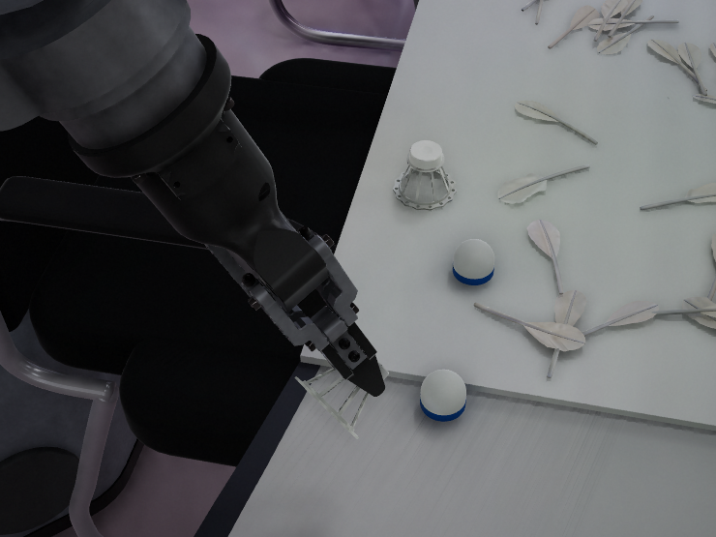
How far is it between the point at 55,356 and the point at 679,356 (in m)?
0.64

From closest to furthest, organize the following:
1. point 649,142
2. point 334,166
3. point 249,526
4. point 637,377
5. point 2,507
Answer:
point 249,526, point 637,377, point 649,142, point 334,166, point 2,507

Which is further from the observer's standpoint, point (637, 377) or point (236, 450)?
point (236, 450)

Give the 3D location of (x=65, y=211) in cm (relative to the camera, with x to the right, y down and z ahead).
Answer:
(-23.3, -4.5, 85.3)

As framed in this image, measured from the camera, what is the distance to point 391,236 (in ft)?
2.32

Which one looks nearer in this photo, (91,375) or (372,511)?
(372,511)

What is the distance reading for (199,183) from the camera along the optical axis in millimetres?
418

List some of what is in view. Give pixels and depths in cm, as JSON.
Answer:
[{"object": "white feather", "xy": [551, 338], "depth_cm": 64.0}]

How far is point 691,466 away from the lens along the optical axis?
587mm

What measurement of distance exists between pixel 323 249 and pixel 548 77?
0.44 m

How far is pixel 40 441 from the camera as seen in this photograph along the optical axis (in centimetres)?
123.3

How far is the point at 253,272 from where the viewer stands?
45.4cm

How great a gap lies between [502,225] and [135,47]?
0.39 m

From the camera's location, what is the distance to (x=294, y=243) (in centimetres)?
43.7

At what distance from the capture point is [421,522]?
56.7 centimetres

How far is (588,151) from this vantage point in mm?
762

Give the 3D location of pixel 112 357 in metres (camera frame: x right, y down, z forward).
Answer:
(-0.235, 0.085, 1.027)

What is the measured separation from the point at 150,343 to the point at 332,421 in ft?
1.43
